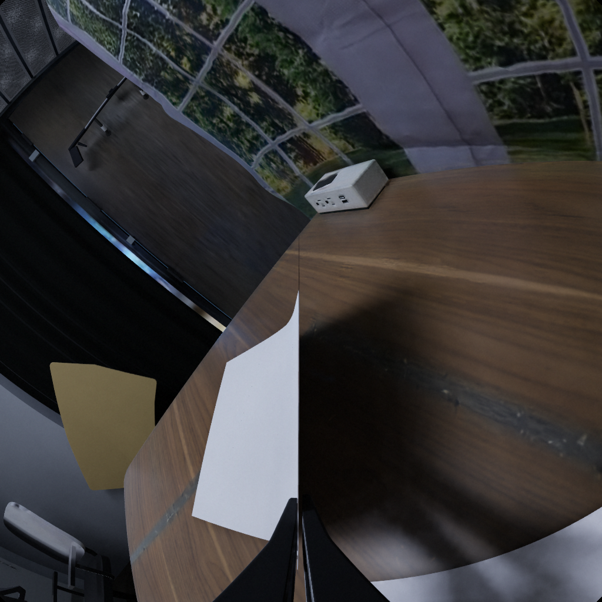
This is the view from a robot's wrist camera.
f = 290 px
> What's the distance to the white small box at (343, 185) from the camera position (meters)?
0.406 m
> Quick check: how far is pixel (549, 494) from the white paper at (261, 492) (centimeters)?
20.2 cm
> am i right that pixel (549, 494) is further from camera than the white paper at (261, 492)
no
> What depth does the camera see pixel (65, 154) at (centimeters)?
106.8 cm
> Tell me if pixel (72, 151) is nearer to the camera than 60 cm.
no
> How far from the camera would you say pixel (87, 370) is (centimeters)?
117.0 cm
